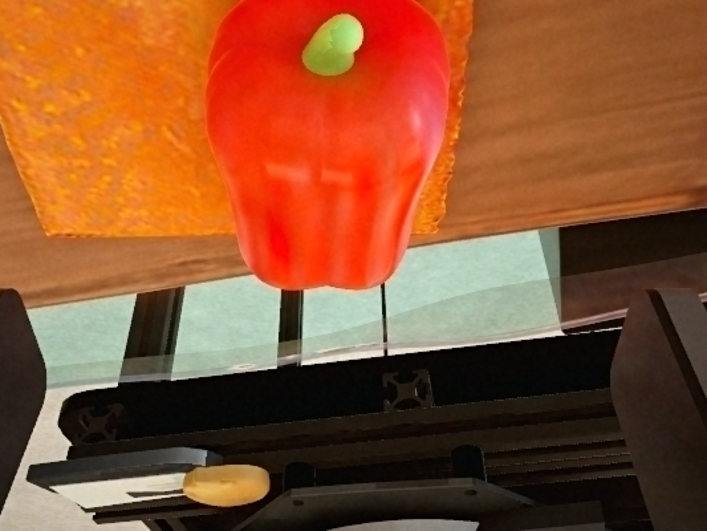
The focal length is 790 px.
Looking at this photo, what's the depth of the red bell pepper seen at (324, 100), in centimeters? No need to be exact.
14 centimeters.
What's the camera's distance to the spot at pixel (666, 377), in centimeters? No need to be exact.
10 centimeters.
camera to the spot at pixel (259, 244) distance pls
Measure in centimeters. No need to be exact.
17 centimeters.
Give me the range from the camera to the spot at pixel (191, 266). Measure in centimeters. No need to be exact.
23 centimeters.
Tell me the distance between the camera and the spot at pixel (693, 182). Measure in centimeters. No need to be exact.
21 centimeters.
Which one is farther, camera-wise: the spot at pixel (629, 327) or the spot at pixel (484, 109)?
The spot at pixel (484, 109).
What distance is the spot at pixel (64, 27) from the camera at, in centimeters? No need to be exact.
17 centimeters.
